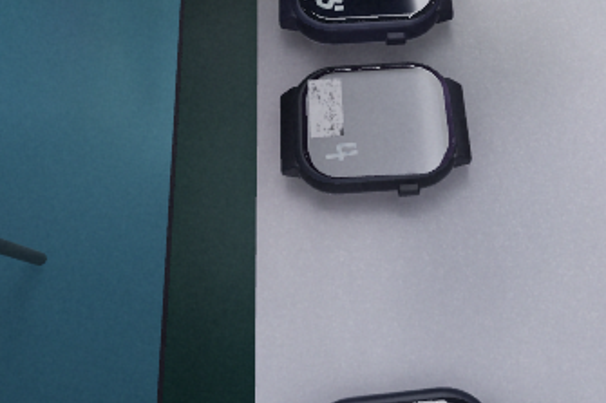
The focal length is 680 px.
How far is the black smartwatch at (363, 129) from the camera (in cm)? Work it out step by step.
Physical size ≈ 5.6 cm
Endpoints: (280, 129), (468, 129)
Size in pixels = 468 - 280 = 188 px
Distance from the camera = focal length × physical size / size in pixels = 680 × 5.6 / 188 = 20.3 cm
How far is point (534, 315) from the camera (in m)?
0.191
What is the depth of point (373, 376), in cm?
18.3
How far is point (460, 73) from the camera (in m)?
0.222
